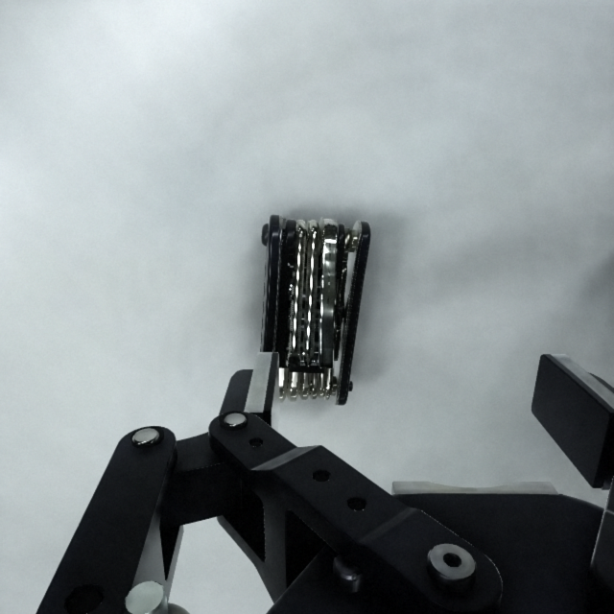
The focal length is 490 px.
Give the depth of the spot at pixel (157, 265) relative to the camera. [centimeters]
22.9 centimeters
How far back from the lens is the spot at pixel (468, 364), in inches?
9.9 inches
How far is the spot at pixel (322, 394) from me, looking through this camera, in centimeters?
22.8 centimeters
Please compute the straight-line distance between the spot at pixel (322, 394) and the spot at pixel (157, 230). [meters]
0.108 meters
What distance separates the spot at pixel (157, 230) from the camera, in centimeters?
22.4 centimeters
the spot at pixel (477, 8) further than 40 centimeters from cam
no
